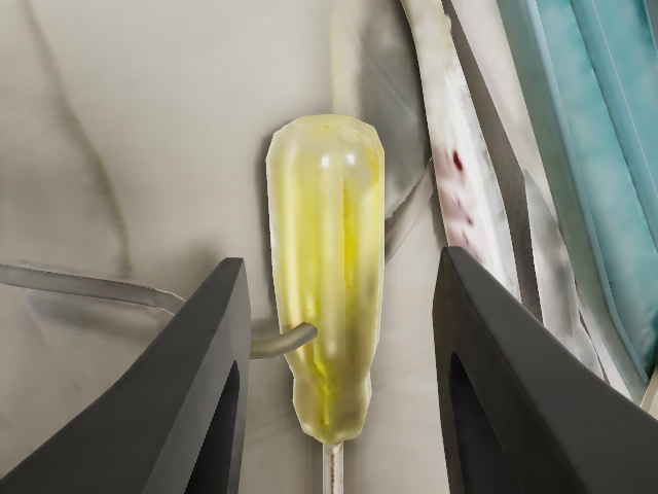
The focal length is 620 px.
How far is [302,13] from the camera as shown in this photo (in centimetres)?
10.8

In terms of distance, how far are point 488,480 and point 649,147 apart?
0.159 ft

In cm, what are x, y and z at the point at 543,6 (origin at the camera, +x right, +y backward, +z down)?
(2.5, -7.3, -2.8)

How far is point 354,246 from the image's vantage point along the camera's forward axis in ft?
0.337

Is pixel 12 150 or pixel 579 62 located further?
pixel 12 150

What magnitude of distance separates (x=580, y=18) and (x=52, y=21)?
7.7 centimetres

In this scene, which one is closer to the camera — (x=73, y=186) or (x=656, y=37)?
(x=656, y=37)

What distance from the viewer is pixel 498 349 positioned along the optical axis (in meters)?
0.062

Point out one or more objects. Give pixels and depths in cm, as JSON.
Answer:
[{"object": "yellow screwdriver", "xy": [312, 237], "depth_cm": 10.1}]

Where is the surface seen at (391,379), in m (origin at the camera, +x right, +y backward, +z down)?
(0.014, -0.136, 0.029)

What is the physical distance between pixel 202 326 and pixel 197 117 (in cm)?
4.9

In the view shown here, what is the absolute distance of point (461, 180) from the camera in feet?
0.376

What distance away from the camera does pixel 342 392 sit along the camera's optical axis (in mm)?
116

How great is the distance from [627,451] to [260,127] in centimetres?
8.2

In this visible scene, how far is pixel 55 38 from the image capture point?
9.8 centimetres

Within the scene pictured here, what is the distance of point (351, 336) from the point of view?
109mm

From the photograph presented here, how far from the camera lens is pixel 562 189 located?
85 millimetres

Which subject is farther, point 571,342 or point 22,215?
point 571,342
